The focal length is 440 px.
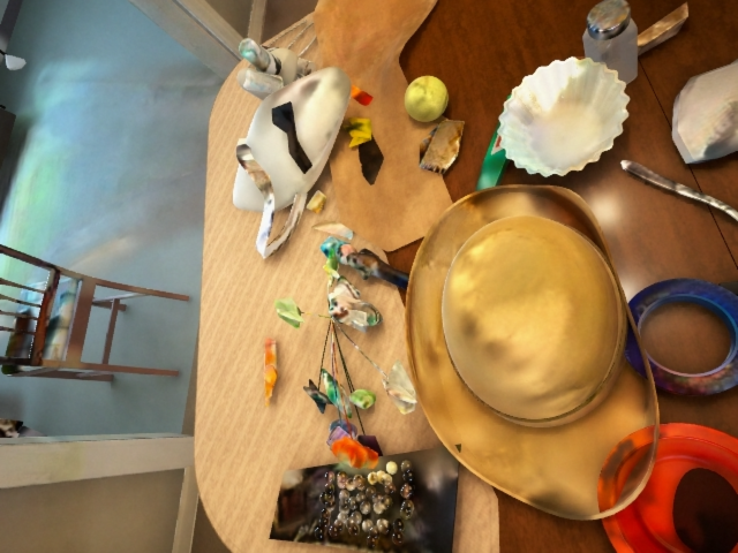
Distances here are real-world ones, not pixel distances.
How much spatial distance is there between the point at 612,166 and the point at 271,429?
0.591 metres

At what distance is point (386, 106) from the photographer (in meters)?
0.721

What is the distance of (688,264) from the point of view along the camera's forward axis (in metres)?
0.463

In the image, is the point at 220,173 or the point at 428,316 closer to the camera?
the point at 428,316

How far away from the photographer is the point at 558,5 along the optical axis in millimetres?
630

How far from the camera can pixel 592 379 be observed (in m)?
0.419

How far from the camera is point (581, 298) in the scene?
1.286ft

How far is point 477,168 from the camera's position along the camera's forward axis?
2.033 ft

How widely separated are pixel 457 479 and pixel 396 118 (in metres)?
0.533

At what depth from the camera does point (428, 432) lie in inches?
21.58

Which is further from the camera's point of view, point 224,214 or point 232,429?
point 224,214

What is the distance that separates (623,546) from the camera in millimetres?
394

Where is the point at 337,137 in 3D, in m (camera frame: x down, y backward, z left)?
(-0.238, -0.750, 0.054)

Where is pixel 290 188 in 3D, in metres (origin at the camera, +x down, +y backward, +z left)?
(-0.147, -0.732, 0.132)

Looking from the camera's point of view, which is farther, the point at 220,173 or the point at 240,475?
the point at 220,173

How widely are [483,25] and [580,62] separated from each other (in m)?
0.228

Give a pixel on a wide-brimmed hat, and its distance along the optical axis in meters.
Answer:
[546, 342], 0.397 meters

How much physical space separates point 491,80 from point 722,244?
37.3 cm
